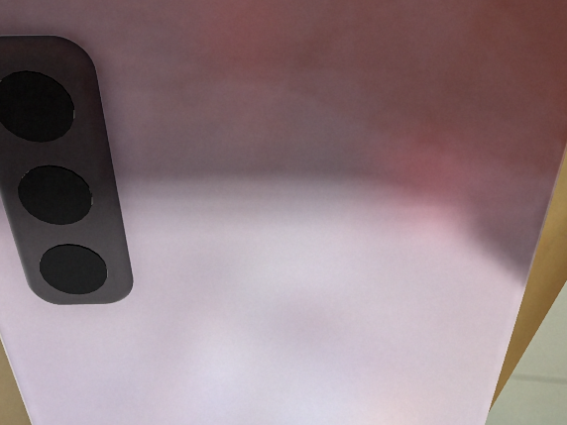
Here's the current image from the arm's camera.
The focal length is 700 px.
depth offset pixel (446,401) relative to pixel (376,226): 21 mm.
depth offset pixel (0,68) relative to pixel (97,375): -31 mm.
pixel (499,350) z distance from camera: 98 mm.
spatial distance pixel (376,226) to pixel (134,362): 39 mm.
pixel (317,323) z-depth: 93 mm.
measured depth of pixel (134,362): 97 mm.
